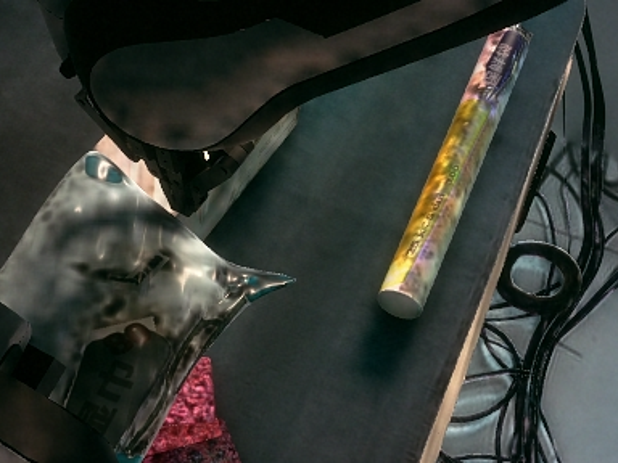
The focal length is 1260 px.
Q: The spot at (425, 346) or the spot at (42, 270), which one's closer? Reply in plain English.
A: The nearer one is the spot at (42, 270).
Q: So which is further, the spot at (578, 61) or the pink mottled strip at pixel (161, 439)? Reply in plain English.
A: It's the spot at (578, 61).
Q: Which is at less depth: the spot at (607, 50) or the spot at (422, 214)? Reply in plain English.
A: The spot at (422, 214) is in front.
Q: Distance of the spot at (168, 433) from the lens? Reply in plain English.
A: Around 94.4 centimeters.
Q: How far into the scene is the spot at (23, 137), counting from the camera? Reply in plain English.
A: Maybe 107.5 centimeters.
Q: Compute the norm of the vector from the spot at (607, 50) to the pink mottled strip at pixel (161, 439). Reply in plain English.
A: Just about 146.9 centimeters.
